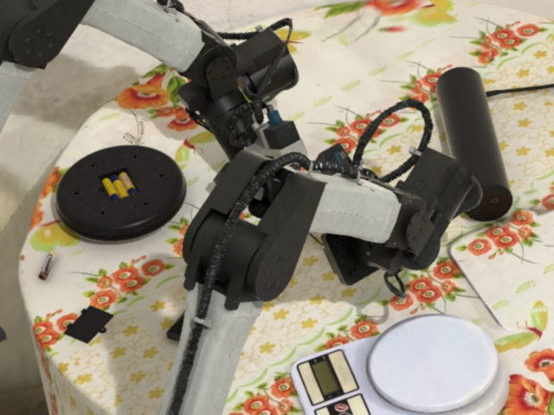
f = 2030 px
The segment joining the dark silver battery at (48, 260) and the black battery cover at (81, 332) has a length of 0.13 m.
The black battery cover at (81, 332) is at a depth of 2.34 m.
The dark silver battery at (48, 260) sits 2.43 m from the camera.
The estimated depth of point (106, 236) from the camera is 2.43 m.
